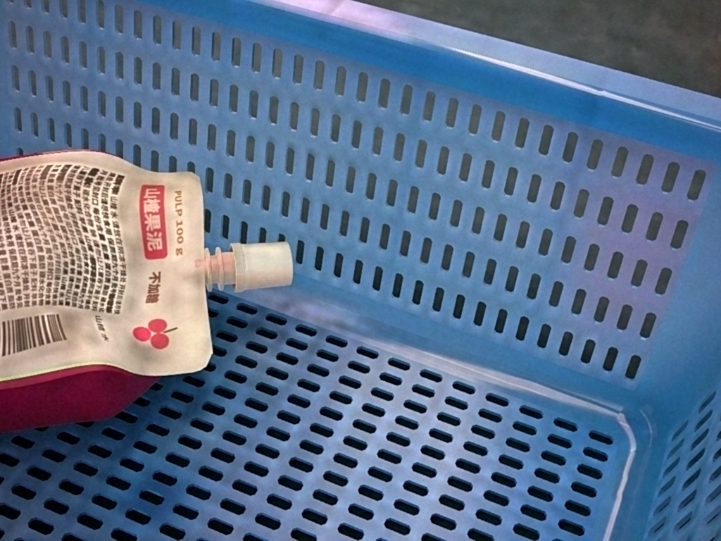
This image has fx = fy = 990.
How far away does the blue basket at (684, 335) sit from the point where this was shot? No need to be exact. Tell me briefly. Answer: The camera is 31 centimetres from the blue basket at (684, 335).
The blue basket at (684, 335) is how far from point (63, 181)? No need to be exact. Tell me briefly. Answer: I'd say 21 centimetres.
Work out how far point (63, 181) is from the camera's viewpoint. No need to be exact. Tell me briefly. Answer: Depth: 33 centimetres.
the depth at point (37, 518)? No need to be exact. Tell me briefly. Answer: The depth is 30 centimetres.
